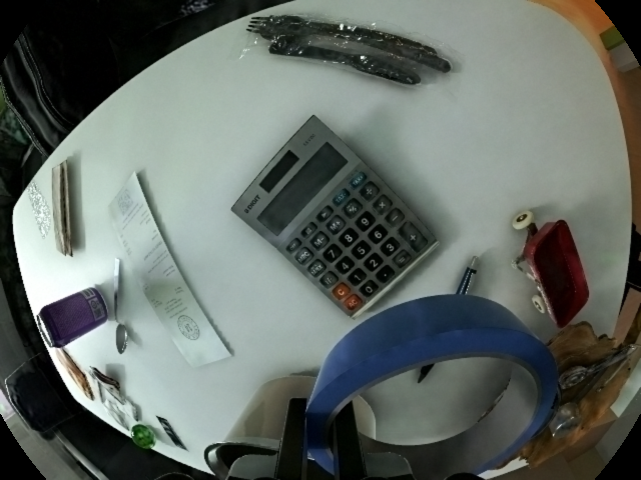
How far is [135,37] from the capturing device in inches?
14.69

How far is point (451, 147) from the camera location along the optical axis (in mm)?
180

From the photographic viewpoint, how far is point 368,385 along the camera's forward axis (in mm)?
60

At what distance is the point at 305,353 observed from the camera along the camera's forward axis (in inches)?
9.33

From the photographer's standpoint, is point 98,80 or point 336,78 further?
point 98,80

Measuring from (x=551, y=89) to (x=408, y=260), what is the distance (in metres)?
0.241

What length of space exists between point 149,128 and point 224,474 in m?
0.392

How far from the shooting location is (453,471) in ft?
0.213

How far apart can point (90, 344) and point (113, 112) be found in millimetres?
460

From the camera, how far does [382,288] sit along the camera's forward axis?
0.199 metres

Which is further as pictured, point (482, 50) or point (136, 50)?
point (136, 50)

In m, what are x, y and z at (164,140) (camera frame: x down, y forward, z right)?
(-0.109, 0.223, -0.170)

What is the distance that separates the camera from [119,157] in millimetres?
239

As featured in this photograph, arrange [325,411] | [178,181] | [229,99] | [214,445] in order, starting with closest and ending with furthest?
1. [325,411]
2. [214,445]
3. [229,99]
4. [178,181]

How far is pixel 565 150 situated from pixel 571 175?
26 mm

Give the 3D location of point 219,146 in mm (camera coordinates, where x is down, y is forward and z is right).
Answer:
(-89, 213, -95)

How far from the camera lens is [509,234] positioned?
18.2 cm
